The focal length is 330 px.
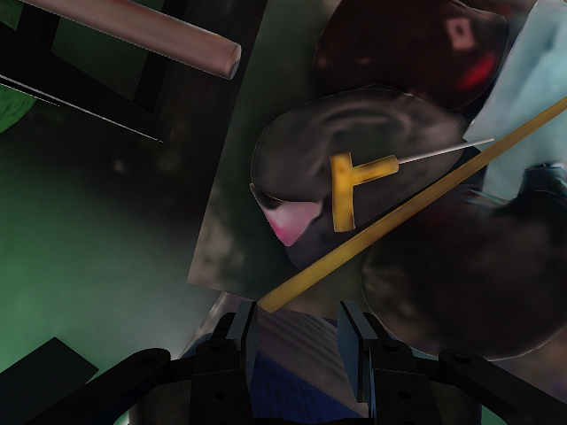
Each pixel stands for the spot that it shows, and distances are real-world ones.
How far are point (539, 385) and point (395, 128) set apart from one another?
0.314 m

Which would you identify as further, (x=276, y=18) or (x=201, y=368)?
(x=276, y=18)

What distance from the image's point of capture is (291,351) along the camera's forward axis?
513 mm

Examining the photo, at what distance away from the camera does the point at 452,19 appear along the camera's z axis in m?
0.285

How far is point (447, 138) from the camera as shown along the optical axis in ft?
1.035

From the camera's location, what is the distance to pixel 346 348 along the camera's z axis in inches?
4.89

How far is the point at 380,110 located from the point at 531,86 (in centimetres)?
14.4

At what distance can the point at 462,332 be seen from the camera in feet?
1.035

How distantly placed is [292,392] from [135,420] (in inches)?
14.04

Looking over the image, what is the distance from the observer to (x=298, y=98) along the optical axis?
1.063ft

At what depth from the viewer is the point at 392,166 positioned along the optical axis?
0.304 meters

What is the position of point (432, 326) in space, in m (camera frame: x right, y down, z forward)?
(0.144, 0.110, 0.318)

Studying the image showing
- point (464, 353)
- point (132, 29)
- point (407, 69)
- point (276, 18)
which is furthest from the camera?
point (276, 18)

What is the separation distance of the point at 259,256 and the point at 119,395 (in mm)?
253

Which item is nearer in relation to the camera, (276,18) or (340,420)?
(340,420)

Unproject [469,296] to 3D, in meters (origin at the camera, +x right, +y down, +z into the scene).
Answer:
(0.173, 0.078, 0.306)

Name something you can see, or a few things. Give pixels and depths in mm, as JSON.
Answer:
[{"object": "brown rod", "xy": [159, 31], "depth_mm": 122}]

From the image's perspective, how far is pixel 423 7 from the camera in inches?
10.94
